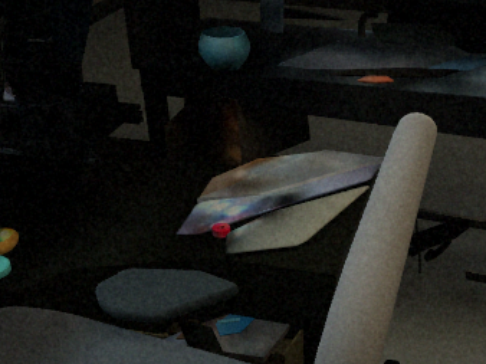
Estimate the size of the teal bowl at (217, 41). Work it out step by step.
Actual size ~ 10.8 cm
Edges: (198, 48), (249, 48)
Size in the image = 249 - 198 = 51 px
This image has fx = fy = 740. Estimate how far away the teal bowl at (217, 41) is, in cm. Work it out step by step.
Distance = focal length * actual size / size in the image = 740 * 10.8 / 51 = 156.7 cm
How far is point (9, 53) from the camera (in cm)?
136.9
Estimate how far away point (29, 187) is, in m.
1.543
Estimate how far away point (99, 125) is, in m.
1.268
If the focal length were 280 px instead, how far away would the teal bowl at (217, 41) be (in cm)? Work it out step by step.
Distance = focal length * actual size / size in the image = 280 * 10.8 / 51 = 59.3 cm
